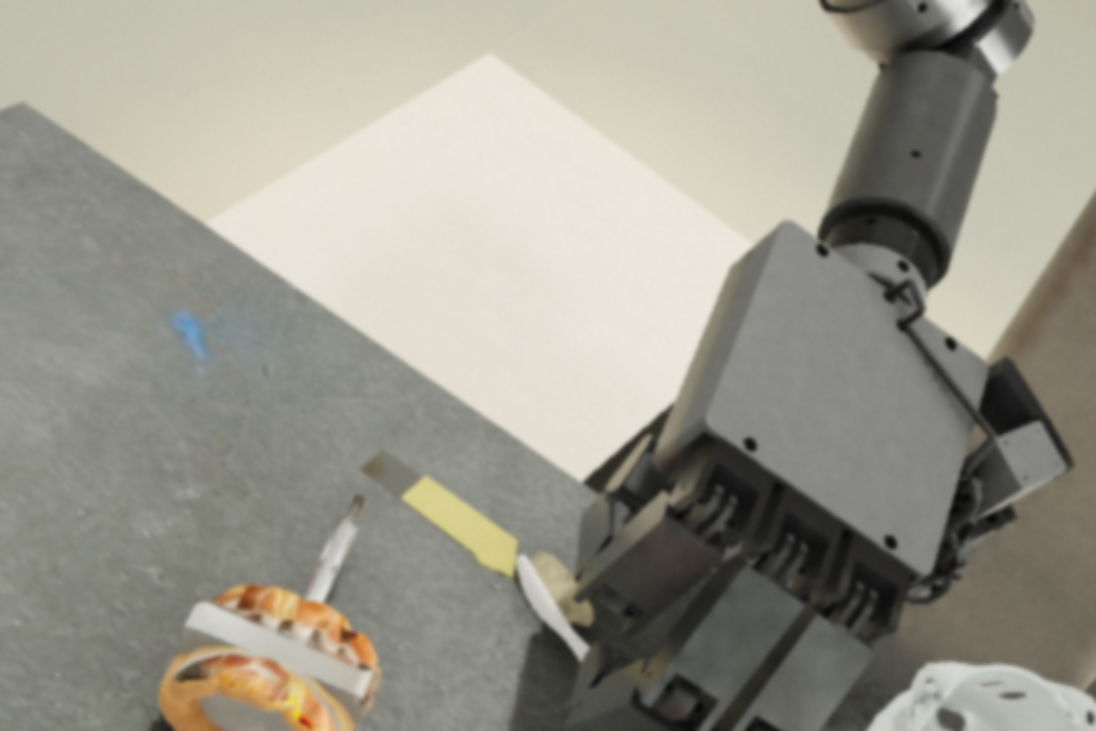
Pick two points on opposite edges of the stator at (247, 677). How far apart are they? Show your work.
Actual span ≈ 6.8 cm
Endpoints: (178, 649), (360, 722)
Apparent span = sqrt((360 - 178)^2 + (722 - 649)^2) = 196 px
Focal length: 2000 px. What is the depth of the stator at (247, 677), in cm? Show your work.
Distance = focal length * actual span / apparent span = 2000 * 6.8 / 196 = 69.4 cm
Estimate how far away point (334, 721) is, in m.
0.678
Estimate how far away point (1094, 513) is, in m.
0.996
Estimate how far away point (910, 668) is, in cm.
112.5
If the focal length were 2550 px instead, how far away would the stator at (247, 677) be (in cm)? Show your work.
Distance = focal length * actual span / apparent span = 2550 * 6.8 / 196 = 88.5 cm
